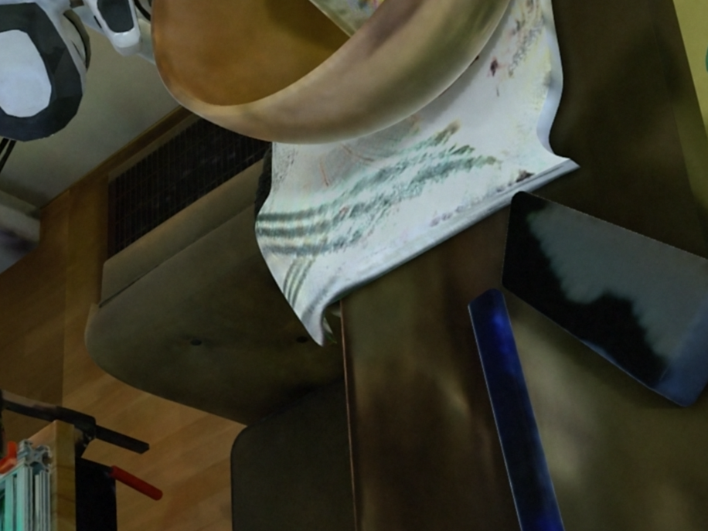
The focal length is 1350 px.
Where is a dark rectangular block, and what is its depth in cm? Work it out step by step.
Position in the image: (604, 281)
Endpoints: (578, 339), (644, 235)
Size in the image = √((644 − 578)² + (339 − 235)²) = 123 px
True size ≈ 6.2 cm
Depth = focal length × true size ÷ size in the image = 1350 × 6.2 ÷ 123 = 68.0 cm
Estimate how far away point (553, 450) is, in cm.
71.9
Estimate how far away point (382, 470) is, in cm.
79.5
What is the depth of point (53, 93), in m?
1.04
